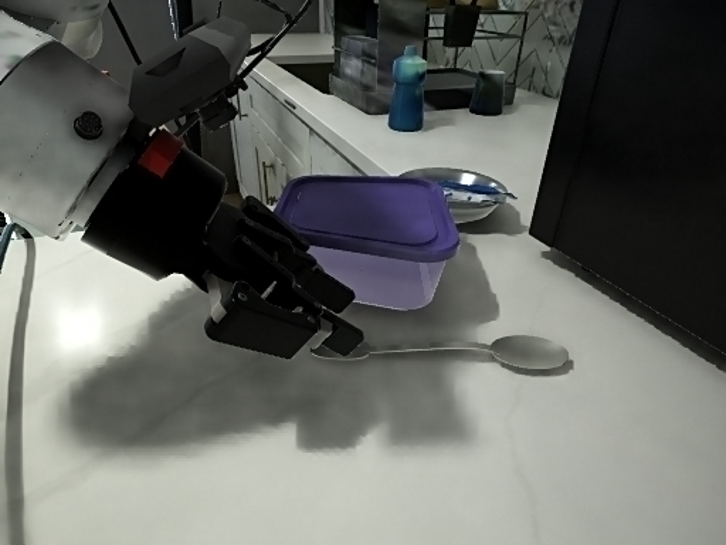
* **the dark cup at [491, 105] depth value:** 1.010 m
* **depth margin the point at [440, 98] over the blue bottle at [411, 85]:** 0.183 m
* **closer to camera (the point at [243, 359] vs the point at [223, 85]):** The point at [223, 85]
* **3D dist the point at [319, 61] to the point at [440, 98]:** 1.016 m
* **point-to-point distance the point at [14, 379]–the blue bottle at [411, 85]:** 0.756 m
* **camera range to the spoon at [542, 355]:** 0.351 m
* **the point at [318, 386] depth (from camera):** 0.323 m
